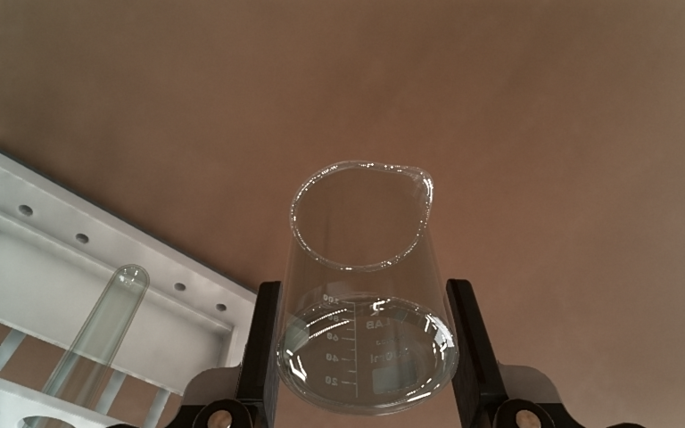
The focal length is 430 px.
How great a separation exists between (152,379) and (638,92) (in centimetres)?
26.7

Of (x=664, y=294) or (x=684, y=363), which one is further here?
(x=684, y=363)

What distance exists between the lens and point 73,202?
0.209 metres

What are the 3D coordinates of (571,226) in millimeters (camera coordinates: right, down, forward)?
(126, 7, 237)

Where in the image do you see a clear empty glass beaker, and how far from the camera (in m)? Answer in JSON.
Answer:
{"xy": [350, 343], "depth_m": 0.105}

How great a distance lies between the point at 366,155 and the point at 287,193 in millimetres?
45

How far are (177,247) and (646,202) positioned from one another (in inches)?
10.02

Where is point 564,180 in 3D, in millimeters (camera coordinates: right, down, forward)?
(113, -17, 219)

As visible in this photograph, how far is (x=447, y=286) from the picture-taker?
4.97 inches

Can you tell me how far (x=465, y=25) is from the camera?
17.4cm

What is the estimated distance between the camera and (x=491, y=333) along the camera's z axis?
0.290 m

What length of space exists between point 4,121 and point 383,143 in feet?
0.566

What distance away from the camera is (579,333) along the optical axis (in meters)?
0.292

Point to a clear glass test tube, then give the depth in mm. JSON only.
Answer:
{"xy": [96, 348], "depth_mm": 183}

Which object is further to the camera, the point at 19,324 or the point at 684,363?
the point at 684,363

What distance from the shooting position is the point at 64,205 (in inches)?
8.15

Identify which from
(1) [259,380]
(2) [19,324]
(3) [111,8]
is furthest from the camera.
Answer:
(2) [19,324]

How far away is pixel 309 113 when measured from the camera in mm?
195

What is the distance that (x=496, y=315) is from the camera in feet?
0.915
